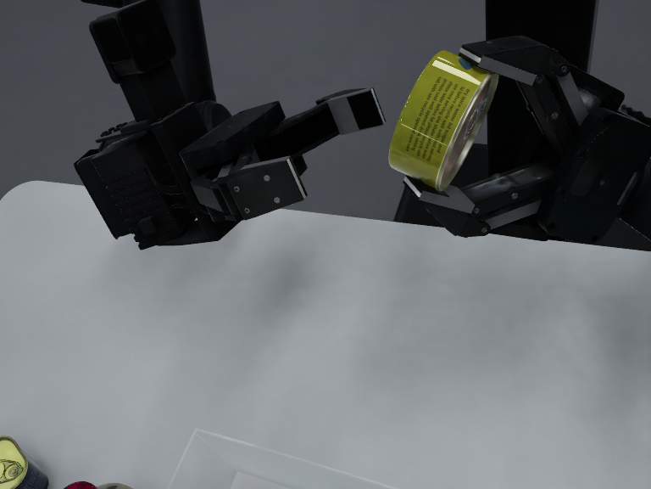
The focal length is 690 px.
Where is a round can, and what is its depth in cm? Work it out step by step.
Location: (426, 139)
Endpoints: (413, 178), (468, 62)
Apparent size = √((468 - 413)² + (178 - 62)²) = 128 px
Real size ≈ 7.0 cm
Depth = focal length × real size / apparent size = 690 × 7.0 / 128 = 37.7 cm
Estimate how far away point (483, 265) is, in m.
0.691
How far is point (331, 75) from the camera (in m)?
2.199
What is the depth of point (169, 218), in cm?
55.4
